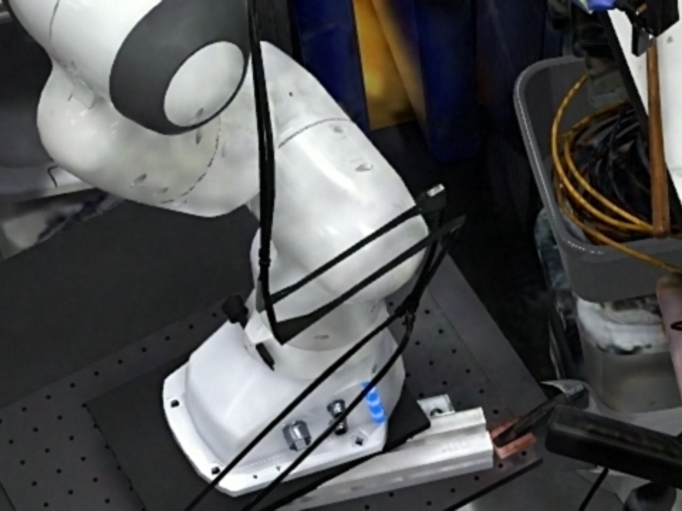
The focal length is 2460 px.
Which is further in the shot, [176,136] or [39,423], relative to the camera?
[39,423]

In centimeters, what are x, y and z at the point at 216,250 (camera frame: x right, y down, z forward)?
(-12.3, -0.5, 242.7)

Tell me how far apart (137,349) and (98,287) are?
91mm

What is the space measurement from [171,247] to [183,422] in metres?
0.25

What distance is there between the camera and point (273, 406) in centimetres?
216.3

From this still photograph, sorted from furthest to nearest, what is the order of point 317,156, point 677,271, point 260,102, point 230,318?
1. point 677,271
2. point 230,318
3. point 317,156
4. point 260,102

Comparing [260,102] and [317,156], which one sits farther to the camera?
[317,156]

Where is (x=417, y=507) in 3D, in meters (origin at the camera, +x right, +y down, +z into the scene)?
(0.070, 0.231, 2.251)

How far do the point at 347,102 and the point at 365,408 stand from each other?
3.279 feet

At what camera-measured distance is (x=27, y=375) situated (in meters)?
2.36

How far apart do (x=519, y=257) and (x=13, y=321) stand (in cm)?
107.2

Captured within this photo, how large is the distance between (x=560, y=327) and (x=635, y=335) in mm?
407

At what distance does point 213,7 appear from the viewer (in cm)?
163.9

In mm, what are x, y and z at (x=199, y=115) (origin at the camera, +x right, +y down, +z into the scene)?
(-96, -95, 1667)

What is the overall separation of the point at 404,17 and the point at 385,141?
259 millimetres

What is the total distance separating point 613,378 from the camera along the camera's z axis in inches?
107.71

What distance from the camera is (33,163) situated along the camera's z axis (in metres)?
2.99

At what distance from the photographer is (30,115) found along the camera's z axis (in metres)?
3.03

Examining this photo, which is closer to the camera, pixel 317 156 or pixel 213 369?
pixel 317 156

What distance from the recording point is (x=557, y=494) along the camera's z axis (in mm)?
2267

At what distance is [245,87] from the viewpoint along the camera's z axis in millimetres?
1860

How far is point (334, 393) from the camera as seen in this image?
216.6cm

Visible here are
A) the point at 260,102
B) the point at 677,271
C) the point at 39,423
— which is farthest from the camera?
the point at 677,271
